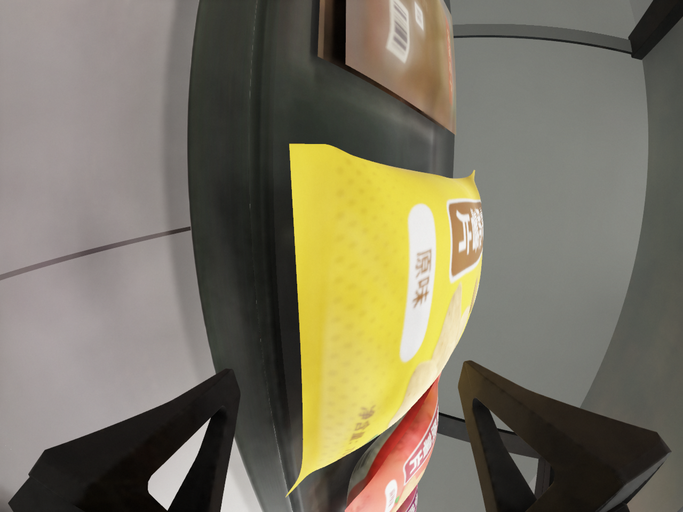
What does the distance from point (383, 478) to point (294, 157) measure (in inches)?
10.66

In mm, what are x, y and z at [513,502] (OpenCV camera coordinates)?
(54, 77, 61)

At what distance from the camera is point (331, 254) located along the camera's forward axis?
8.9 cm

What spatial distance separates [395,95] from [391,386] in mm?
187

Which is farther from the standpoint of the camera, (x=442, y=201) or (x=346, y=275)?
(x=442, y=201)

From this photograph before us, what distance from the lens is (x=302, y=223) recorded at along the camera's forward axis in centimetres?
7.5

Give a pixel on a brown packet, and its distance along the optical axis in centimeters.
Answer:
(407, 37), 14.5 centimeters

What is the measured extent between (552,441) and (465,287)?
110mm

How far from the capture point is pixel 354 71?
144 mm

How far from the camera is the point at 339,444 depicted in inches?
4.70

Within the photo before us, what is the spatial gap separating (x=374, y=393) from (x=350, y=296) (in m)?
0.05

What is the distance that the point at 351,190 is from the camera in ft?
0.28

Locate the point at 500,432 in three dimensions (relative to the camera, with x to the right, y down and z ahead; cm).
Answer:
(30.9, 34.3, 45.8)

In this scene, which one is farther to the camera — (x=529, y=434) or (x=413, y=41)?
(x=413, y=41)

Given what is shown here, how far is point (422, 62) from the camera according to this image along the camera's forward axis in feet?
0.57

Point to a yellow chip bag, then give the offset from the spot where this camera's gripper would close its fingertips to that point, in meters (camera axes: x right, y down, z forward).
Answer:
(384, 233), offset (0.011, -0.054, -0.008)

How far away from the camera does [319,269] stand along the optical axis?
0.288ft

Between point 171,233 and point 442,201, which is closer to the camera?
point 442,201

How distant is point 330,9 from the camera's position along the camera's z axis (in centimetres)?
11.6
